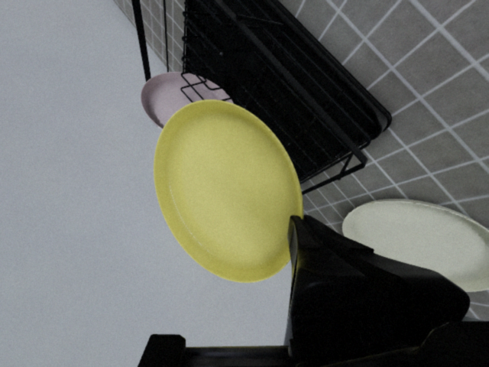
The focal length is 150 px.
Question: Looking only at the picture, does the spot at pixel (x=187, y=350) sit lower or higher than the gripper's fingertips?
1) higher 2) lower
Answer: 2) lower

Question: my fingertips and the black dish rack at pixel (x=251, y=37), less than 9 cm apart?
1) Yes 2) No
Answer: 2) No

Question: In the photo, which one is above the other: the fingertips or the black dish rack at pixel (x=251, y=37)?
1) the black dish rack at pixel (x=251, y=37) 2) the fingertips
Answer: 1) the black dish rack at pixel (x=251, y=37)

